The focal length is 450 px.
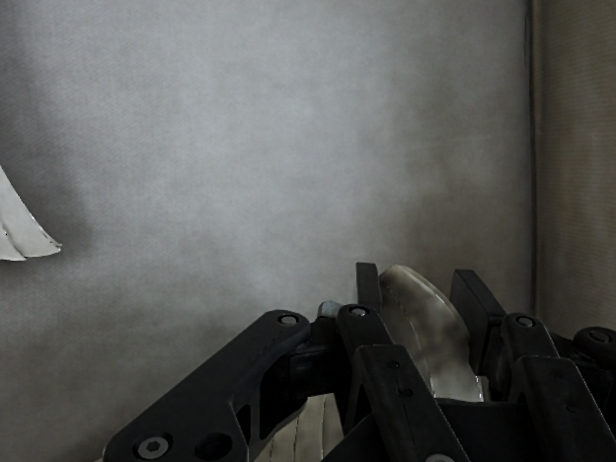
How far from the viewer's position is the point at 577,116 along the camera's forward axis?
296 millimetres

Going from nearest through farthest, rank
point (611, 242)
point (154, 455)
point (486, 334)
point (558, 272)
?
1. point (154, 455)
2. point (486, 334)
3. point (611, 242)
4. point (558, 272)

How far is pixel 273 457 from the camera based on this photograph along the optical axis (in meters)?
0.164

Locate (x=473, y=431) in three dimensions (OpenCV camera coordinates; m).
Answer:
(0.032, 0.038, 0.085)

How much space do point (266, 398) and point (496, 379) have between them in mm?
64

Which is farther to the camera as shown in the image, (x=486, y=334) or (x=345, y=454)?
(x=486, y=334)

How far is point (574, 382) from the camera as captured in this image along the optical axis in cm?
8.9

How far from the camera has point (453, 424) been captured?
87 mm

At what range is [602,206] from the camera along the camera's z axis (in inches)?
11.08

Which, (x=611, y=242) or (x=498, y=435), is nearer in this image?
(x=498, y=435)

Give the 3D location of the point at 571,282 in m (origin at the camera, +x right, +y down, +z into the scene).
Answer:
(0.188, 0.037, 0.311)

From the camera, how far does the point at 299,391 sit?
0.120 metres

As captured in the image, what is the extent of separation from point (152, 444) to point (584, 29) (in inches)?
13.36

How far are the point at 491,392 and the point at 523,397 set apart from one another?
30 millimetres

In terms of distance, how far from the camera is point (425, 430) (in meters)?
0.075

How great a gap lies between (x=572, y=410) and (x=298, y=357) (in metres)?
0.061

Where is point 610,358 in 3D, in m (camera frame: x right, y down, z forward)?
(0.074, 0.031, 0.107)

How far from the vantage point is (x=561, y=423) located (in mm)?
79

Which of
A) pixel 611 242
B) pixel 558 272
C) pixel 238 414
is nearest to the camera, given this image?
pixel 238 414

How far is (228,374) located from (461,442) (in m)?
0.047

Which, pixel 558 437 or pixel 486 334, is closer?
pixel 558 437

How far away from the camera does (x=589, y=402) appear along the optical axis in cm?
8.4
